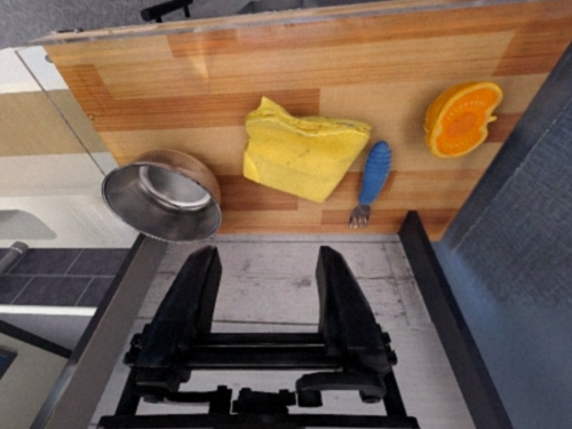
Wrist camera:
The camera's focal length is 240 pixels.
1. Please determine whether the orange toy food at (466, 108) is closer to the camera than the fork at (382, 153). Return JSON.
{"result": true}
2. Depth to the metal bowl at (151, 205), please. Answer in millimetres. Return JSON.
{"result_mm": 291}
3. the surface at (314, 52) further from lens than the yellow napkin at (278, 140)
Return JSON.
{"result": false}
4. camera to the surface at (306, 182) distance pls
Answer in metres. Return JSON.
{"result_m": 0.265}
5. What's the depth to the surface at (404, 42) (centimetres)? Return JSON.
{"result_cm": 17.3}
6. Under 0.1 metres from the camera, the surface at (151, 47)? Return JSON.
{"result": false}
